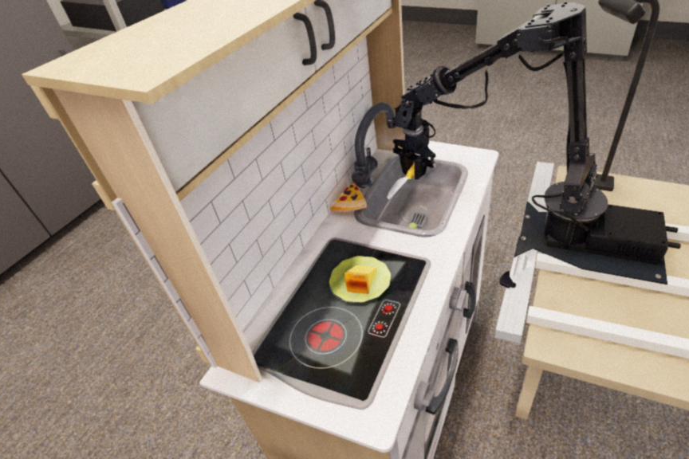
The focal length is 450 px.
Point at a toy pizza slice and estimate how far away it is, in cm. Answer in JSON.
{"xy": [353, 194], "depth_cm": 89.3}
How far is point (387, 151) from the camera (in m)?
1.029
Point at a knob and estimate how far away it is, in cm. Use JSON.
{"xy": [423, 386], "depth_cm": 63.0}
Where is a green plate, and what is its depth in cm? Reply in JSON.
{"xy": [380, 278], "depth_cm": 73.4}
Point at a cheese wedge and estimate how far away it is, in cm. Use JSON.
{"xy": [362, 280], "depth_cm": 69.6}
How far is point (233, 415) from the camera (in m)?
1.165
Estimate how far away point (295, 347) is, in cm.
65.0
